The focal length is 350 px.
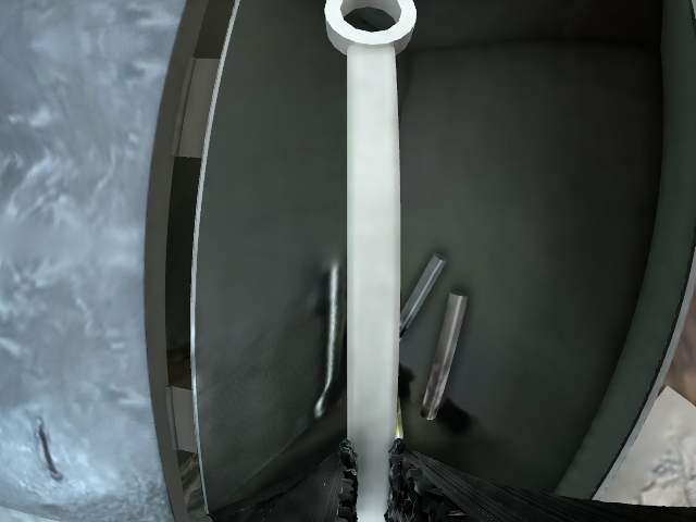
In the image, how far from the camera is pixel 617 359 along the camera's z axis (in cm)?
17.3

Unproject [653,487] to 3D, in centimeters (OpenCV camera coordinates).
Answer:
(30.5, 22.6, 20.0)

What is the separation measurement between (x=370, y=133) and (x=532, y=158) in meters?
0.198

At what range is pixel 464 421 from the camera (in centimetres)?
25.2

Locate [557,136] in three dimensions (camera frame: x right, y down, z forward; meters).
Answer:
(0.141, -0.084, 0.197)

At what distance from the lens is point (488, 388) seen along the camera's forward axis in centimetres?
23.8

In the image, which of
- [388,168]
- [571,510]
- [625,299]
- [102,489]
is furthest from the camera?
[102,489]

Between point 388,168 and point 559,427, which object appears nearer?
point 388,168

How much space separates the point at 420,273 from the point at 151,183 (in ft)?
0.681

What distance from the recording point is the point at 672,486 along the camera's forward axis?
185mm

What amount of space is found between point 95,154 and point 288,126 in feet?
0.397

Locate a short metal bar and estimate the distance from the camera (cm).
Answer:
(429, 413), 26.0 cm

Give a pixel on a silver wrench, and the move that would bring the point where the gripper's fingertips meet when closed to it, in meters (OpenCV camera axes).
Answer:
(380, 172), offset (0.001, -0.064, -0.007)

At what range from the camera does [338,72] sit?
226mm

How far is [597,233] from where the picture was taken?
18.3 centimetres

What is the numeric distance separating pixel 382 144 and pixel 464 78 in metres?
0.232

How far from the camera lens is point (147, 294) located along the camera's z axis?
0.186m

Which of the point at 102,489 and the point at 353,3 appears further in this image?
the point at 102,489

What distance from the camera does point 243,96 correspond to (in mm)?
182
